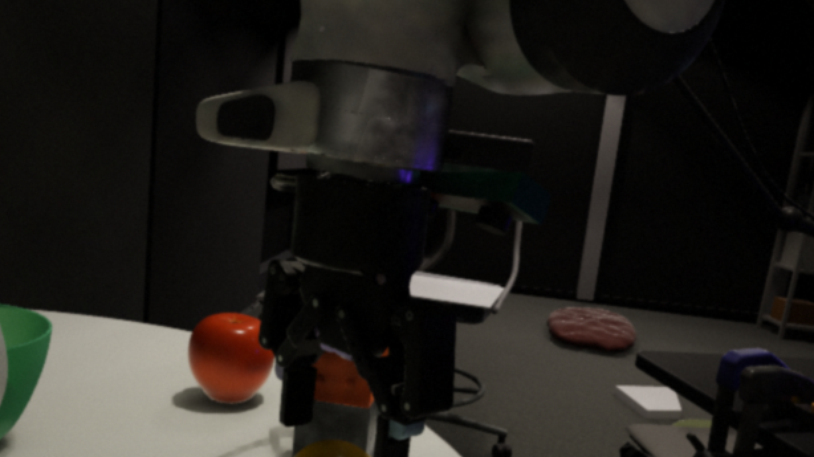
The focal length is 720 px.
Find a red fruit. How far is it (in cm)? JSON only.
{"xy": [235, 343], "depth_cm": 60.8}
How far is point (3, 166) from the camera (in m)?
1.663
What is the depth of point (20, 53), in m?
1.674
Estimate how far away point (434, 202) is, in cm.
48.0
